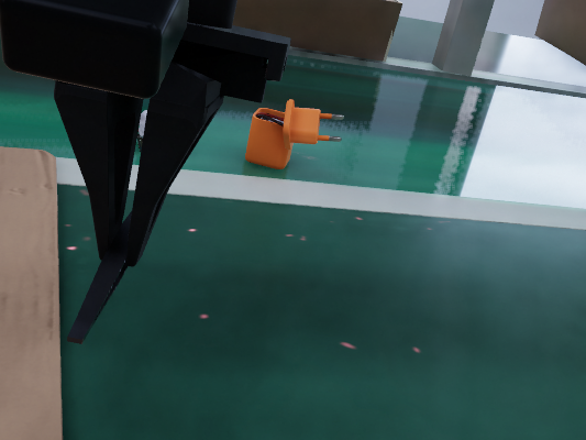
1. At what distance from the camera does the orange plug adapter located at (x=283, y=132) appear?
54.0 cm.
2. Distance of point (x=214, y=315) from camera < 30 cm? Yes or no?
No.
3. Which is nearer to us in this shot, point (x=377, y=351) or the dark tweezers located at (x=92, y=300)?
The dark tweezers located at (x=92, y=300).
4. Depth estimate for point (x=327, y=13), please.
92.0 cm.
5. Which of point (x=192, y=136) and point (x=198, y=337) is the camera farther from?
Point (x=198, y=337).
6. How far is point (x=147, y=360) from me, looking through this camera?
32.9 cm.
